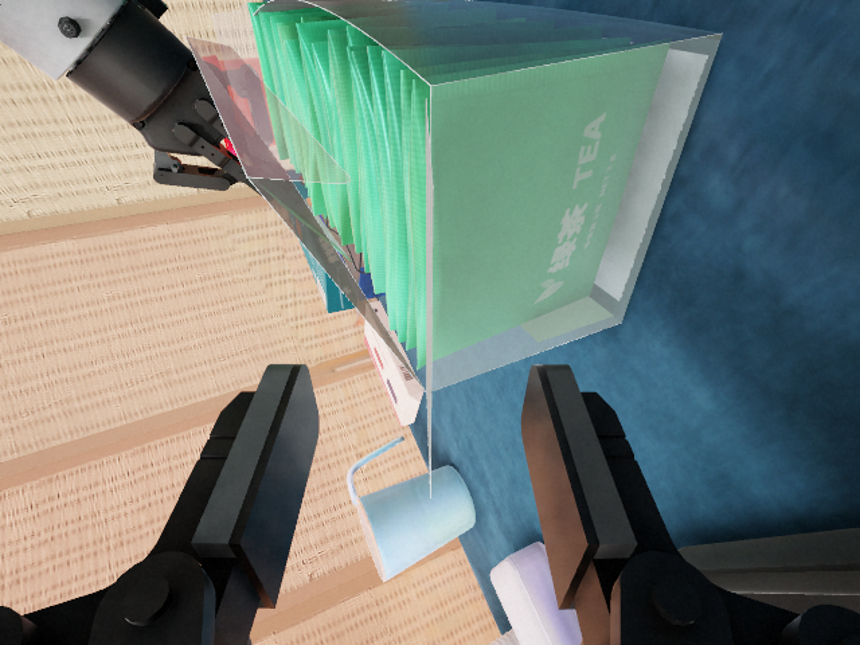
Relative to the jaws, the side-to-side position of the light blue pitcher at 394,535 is 29 millimetres to the left.
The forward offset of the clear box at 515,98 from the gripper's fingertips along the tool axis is 53 millimetres.
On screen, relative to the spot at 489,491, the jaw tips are higher.
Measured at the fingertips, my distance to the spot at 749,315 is 113 millimetres.
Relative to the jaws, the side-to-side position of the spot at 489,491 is 53 millimetres to the right.
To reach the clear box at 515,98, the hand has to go right.
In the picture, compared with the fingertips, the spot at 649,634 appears lower.
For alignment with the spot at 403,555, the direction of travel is left.
